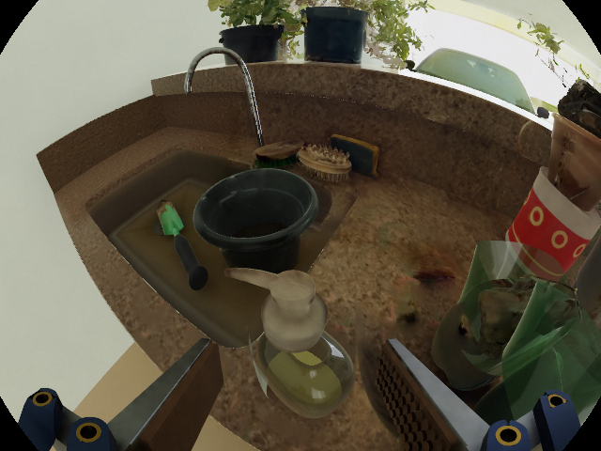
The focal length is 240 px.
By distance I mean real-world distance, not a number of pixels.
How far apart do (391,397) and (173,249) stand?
1.695 feet

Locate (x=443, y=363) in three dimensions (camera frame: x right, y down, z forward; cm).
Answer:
(13.2, 12.7, 16.6)

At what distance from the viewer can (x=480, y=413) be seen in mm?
85

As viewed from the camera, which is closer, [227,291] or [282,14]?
[227,291]

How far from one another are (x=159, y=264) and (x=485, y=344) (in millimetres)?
538

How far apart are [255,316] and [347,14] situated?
2.094 feet

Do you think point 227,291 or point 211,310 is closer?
point 211,310

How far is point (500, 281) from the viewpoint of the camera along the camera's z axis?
17.1cm

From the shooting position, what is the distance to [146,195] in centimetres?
59.3

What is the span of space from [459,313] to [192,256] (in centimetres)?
41.4

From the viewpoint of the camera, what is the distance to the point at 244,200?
18.25 inches

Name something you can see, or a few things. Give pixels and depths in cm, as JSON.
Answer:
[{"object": "dark blue pot", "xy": [347, 32], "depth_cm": 40.9}, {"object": "clear soap pump bottle", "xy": [319, 393], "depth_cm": 10.5}, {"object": "dark plastic pot", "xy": [252, 200], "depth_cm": 47.1}, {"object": "oval wooden knobbed brush", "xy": [321, 163], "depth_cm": 44.1}]

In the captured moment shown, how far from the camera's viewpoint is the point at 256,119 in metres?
0.525

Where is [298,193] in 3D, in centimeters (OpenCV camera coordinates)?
(-0.4, -5.8, 42.4)

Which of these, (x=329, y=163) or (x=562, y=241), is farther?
(x=329, y=163)

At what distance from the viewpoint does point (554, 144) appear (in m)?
0.187

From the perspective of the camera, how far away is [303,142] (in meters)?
0.509

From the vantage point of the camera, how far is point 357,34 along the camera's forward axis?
1.376 ft
